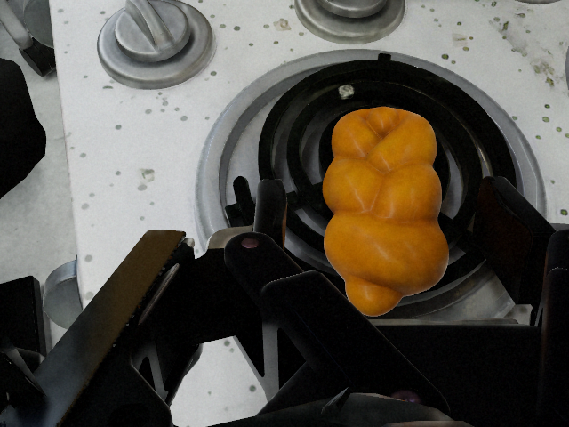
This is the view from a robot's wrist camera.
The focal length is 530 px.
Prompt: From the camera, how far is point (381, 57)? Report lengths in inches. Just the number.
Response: 8.6

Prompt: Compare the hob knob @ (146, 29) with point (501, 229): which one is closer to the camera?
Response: point (501, 229)

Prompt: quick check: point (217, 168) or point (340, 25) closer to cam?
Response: point (217, 168)

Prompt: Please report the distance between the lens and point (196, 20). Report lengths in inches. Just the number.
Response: 9.8

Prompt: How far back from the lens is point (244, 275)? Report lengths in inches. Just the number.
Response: 4.4

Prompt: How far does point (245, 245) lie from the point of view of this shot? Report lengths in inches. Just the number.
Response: 4.7

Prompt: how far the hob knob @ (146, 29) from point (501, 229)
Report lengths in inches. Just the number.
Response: 6.7

